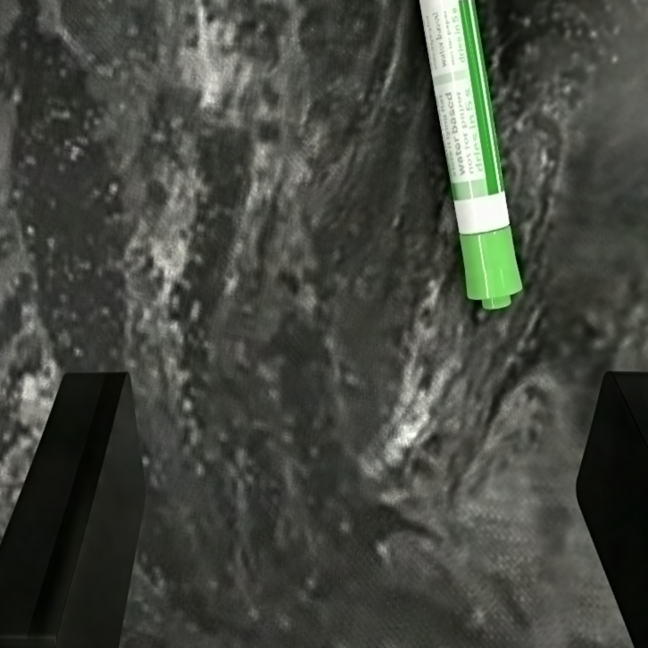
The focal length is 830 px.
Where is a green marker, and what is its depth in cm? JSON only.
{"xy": [453, 32], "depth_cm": 26.3}
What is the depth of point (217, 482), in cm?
31.0
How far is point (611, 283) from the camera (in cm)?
29.8
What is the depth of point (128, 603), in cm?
31.9
